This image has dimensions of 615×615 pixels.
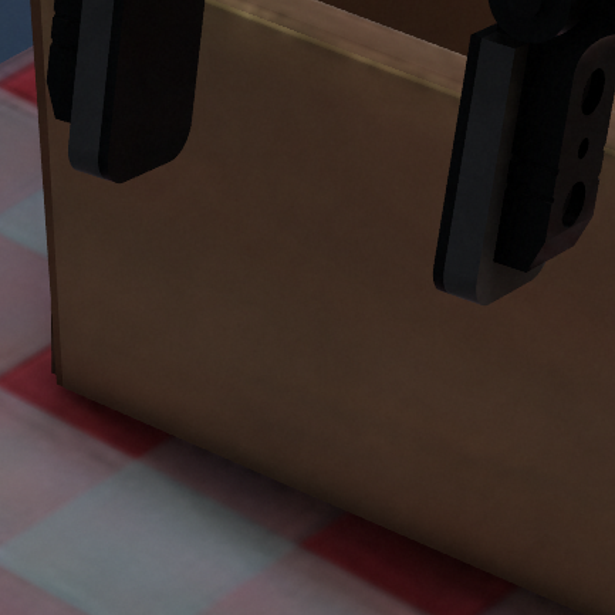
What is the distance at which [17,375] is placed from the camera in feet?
2.810

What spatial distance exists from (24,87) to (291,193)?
0.574 feet

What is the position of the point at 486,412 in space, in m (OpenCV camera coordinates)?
(0.032, 0.019, 0.783)

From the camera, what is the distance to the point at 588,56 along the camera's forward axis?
56.1cm

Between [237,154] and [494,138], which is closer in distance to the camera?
[494,138]

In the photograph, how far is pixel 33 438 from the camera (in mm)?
839

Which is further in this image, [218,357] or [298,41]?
[218,357]

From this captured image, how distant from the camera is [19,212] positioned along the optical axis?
906 millimetres

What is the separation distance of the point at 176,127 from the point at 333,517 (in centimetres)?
21.9

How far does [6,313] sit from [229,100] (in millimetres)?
109

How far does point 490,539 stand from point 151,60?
222mm

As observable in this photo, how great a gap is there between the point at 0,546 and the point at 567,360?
0.119 meters

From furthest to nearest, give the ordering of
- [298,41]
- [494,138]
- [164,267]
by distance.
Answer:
[164,267]
[298,41]
[494,138]

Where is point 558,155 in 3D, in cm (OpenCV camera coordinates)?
(3.3, -2.0, 56.4)

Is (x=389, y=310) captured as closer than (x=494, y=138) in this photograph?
No

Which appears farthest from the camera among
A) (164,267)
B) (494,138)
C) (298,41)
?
(164,267)

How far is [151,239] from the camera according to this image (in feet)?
2.676

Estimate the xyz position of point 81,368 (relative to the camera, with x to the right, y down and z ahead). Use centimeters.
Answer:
(-4.4, 1.2, 84.7)

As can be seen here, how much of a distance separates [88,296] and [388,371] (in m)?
0.072

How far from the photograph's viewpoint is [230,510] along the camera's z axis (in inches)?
32.27

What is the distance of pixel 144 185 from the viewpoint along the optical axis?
80.9 cm

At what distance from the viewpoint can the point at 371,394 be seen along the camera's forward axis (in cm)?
79.9

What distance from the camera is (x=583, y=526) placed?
2.567ft
